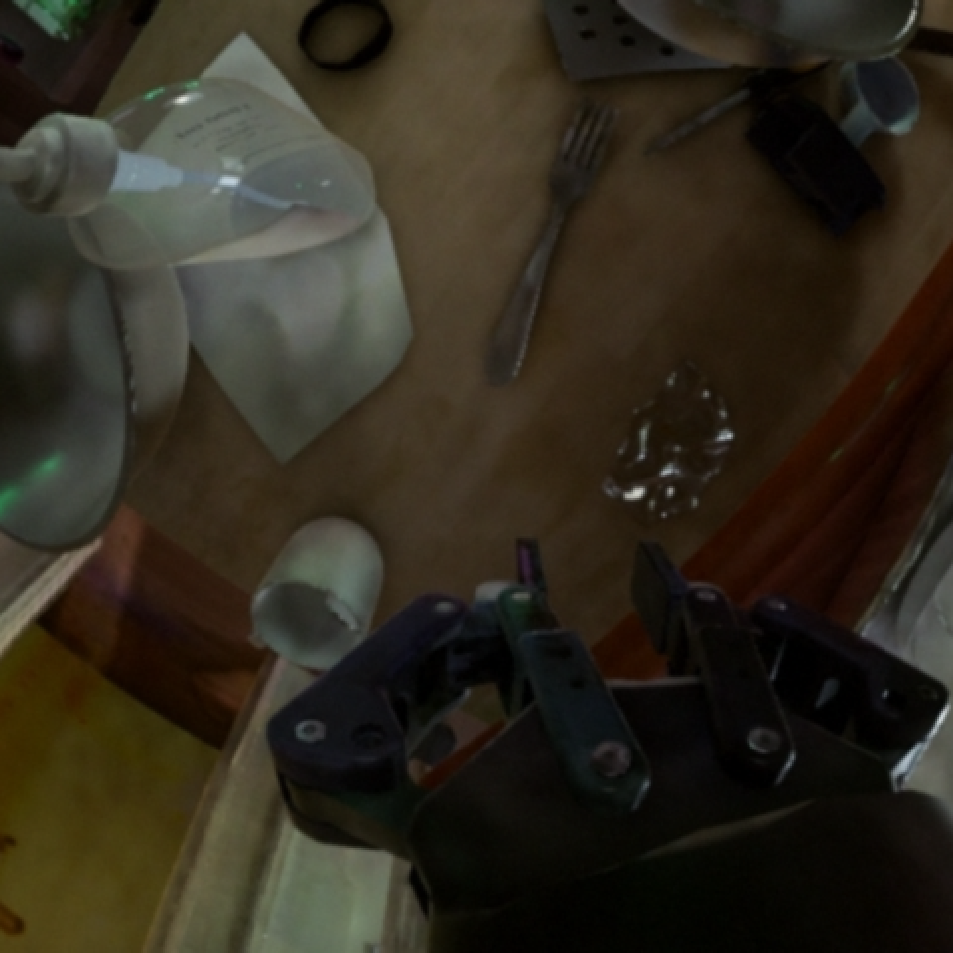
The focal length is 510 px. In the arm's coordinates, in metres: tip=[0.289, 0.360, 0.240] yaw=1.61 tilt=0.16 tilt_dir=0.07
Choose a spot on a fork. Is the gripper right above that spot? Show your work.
Fork: at (507, 332)
Going straight down, the gripper lands at: (540, 395)
Offset right in the picture ≈ -0.025 m
Offset up in the picture ≈ 0.044 m
Picture right, in the arm's axes = (cos(yaw), sin(yaw)) = (cos(1.61), sin(1.61)) = (-0.039, 0.999)
Picture up, in the arm's axes = (-sin(yaw), cos(yaw)) = (-0.999, -0.039)
Move = offset right × picture right + offset up × picture up = -0.025 × (-0.039, 0.999) + 0.044 × (-0.999, -0.039) = (-0.043, -0.027) m
New position = tip + move = (0.289, 0.360) + (-0.043, -0.027) = (0.246, 0.333) m
Length of the move = √((-0.043)² + (-0.027)²) = 0.051 m
Lined up (within 0.02 m)? 0.051 ≥ 0.02, so no
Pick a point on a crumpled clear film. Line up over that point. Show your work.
Crumpled clear film: at (685, 437)
Going straight down, the gripper lands at: (540, 395)
Offset right in the picture ≈ 0.104 m
Offset up in the picture ≈ -0.019 m
Picture right, in the arm's axes = (cos(yaw), sin(yaw)) = (cos(1.61), sin(1.61)) = (-0.039, 0.999)
Picture up, in the arm's axes = (-sin(yaw), cos(yaw)) = (-0.999, -0.039)
Move = offset right × picture right + offset up × picture up = 0.104 × (-0.039, 0.999) + (-0.019) × (-0.999, -0.039) = (0.015, 0.105) m
New position = tip + move = (0.289, 0.360) + (0.015, 0.105) = (0.304, 0.465) m
Length of the move = √(0.015² + 0.105²) = 0.106 m
Already lined up (within 0.02 m)? 0.106 ≥ 0.02, so no
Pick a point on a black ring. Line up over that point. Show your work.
Black ring: at (358, 60)
Going straight down, the gripper lands at: (540, 395)
Offset right in the picture ≈ -0.126 m
Offset up in the picture ≈ 0.231 m
Picture right, in the arm's axes = (cos(yaw), sin(yaw)) = (cos(1.61), sin(1.61)) = (-0.039, 0.999)
Picture up, in the arm's axes = (-sin(yaw), cos(yaw)) = (-0.999, -0.039)
Move = offset right × picture right + offset up × picture up = -0.126 × (-0.039, 0.999) + 0.231 × (-0.999, -0.039) = (-0.226, -0.135) m
New position = tip + move = (0.289, 0.360) + (-0.226, -0.135) = (0.063, 0.225) m
Length of the move = √((-0.226)² + (-0.135)²) = 0.263 m
Already lined up (within 0.02 m)? 0.263 ≥ 0.02, so no
